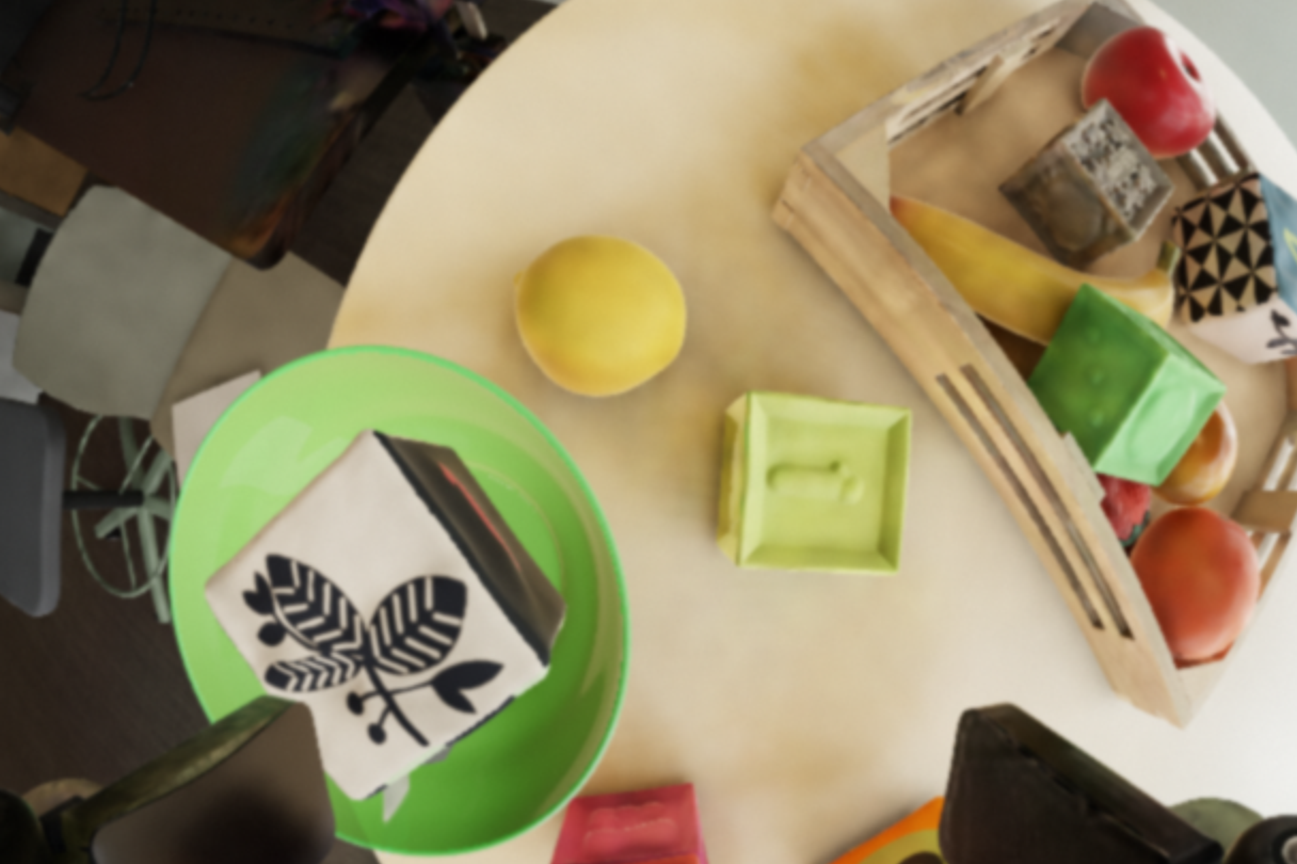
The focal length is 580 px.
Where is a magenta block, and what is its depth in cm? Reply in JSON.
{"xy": [596, 833], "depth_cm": 19.6}
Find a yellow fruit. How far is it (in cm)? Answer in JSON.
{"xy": [577, 284], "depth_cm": 17.3}
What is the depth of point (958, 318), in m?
0.171
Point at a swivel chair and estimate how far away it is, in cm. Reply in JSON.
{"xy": [11, 427], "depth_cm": 65.6}
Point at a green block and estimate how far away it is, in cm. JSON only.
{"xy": [1093, 368], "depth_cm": 17.3}
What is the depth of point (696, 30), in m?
0.224
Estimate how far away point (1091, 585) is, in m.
0.195
